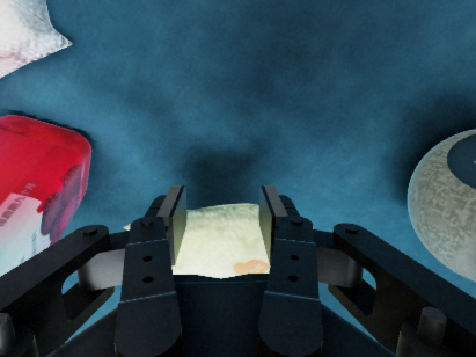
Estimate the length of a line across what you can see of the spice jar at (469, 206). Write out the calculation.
Real span ≈ 9.0 cm
Edge pixels: (469, 129), (469, 280)
Span in pixels = 280 − 129 = 151 px
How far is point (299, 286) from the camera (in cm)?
7.3
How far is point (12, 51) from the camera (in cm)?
16.0
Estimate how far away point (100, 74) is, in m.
0.182
